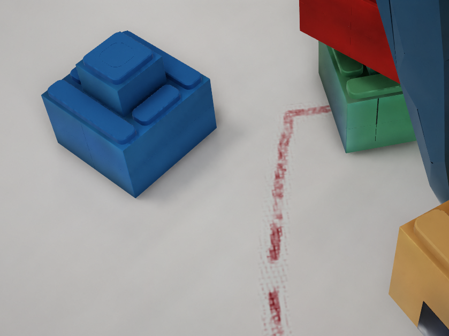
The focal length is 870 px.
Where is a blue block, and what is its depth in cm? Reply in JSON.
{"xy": [132, 138], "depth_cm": 21.7}
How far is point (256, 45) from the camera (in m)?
0.263
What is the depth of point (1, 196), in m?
0.234
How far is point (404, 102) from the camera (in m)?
0.221
